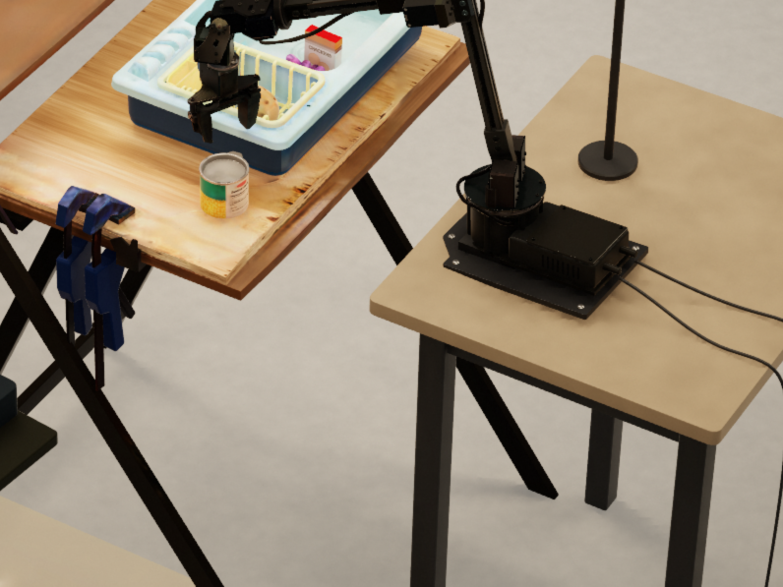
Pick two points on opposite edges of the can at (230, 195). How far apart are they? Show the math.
True size ~ 6.1 cm
Endpoints: (199, 195), (248, 195)
Size in the image = 248 - 199 = 49 px
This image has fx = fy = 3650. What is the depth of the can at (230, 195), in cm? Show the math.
Depth = focal length * true size / size in the image = 3650 * 6.1 / 49 = 454.4 cm
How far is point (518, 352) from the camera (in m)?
4.338
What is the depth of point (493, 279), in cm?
443.5
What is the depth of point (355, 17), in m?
4.808
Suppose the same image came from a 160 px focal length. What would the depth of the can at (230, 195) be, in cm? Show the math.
Depth = focal length * true size / size in the image = 160 * 6.1 / 49 = 19.9 cm
